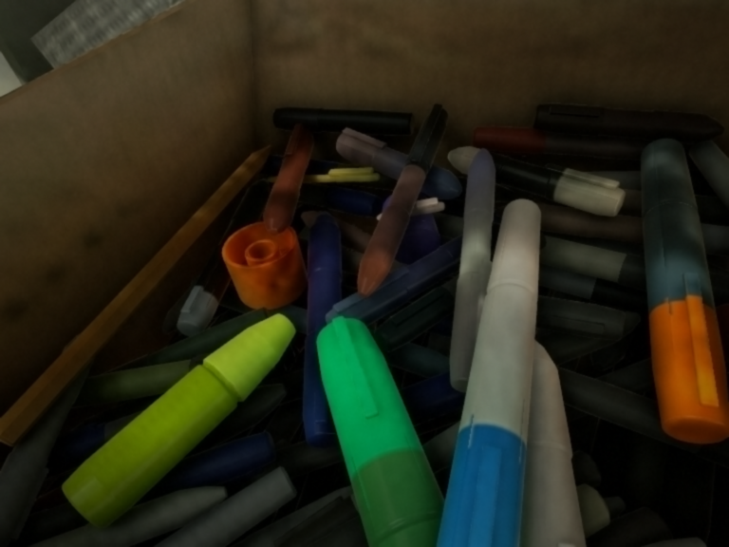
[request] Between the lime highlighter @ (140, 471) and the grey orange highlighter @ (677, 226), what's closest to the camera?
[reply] the lime highlighter
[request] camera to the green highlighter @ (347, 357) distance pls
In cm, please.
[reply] 11.1 cm
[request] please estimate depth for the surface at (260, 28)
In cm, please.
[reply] 18.7 cm
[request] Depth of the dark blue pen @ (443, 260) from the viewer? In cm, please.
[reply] 14.5 cm
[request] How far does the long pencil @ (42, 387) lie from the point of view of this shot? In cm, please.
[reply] 11.8 cm
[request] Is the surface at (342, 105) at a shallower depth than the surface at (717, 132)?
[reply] nope
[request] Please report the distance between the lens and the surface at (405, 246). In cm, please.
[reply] 16.0 cm
